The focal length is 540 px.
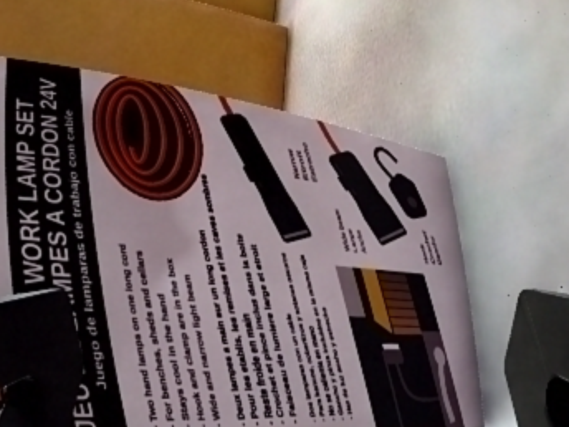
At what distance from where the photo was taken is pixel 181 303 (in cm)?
13.1

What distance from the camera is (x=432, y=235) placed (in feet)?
0.590

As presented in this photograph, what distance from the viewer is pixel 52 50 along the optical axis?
29.8cm

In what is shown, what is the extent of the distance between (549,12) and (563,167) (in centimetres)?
5.7

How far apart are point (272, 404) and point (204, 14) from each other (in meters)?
0.291

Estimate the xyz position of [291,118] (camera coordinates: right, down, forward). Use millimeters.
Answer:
(2, -31, 173)

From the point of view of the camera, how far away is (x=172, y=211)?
141mm

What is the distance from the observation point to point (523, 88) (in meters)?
0.169

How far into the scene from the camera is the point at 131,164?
14.1cm

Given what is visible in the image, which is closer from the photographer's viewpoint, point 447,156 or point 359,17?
point 447,156

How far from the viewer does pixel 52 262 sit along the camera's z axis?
0.396ft

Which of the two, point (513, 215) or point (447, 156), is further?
point (447, 156)

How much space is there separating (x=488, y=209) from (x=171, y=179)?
107 mm

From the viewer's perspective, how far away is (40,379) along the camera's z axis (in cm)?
6.2

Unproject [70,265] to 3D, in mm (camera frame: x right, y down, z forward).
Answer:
(-52, 12, 122)

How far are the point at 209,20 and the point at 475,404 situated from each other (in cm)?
29.4

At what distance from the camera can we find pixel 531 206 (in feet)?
0.522

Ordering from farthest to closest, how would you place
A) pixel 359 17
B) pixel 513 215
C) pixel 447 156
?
1. pixel 359 17
2. pixel 447 156
3. pixel 513 215

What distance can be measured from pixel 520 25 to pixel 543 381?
0.153 m

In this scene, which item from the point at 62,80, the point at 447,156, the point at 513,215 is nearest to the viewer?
the point at 62,80

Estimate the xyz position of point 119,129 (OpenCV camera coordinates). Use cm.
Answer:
(-4.6, -2.4, 14.4)

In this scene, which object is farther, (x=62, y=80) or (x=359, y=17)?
(x=359, y=17)

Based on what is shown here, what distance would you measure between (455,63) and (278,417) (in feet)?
0.503
